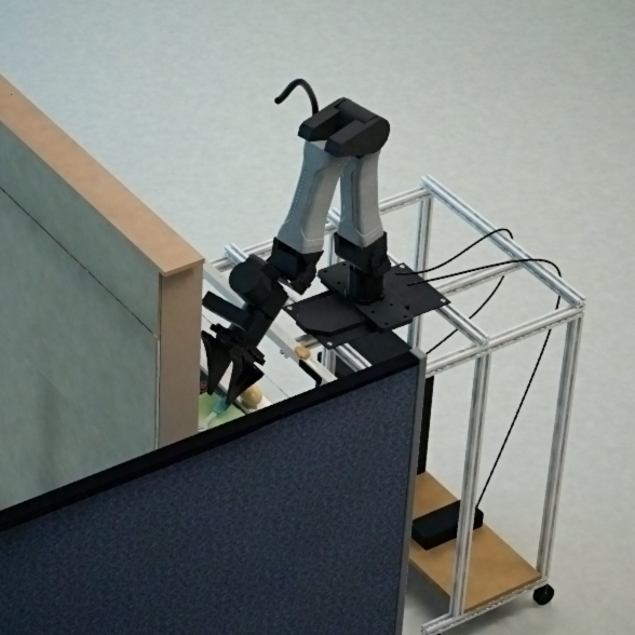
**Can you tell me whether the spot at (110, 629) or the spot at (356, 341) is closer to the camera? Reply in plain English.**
The nearer to the camera, of the spot at (110, 629) and the spot at (356, 341), is the spot at (110, 629).

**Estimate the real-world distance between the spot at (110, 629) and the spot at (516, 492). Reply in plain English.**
Measured in 3D, the distance from the spot at (110, 629) to the spot at (516, 492) is 1.41 m.

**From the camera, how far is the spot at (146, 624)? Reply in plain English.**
The camera is separated from the spot at (146, 624) by 4.30 m.

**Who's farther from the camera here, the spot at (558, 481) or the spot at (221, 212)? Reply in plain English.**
Ranking the spot at (558, 481) and the spot at (221, 212) by depth, the farther comes out as the spot at (221, 212).

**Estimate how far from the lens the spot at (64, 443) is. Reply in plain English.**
The spot at (64, 443) is at a depth of 4.60 m.

